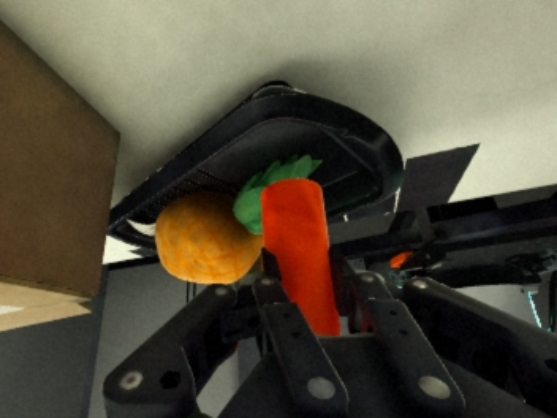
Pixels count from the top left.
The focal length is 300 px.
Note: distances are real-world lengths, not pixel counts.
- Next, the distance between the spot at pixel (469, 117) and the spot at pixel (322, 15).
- 13.1 cm
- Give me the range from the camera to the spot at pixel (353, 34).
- I'd say 15.2 cm.
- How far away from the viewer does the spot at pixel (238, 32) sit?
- That's 14.2 cm.
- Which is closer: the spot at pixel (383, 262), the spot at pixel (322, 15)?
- The spot at pixel (322, 15) is nearer.
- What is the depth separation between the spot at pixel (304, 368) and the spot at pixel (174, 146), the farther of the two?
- Looks like 13.5 cm.
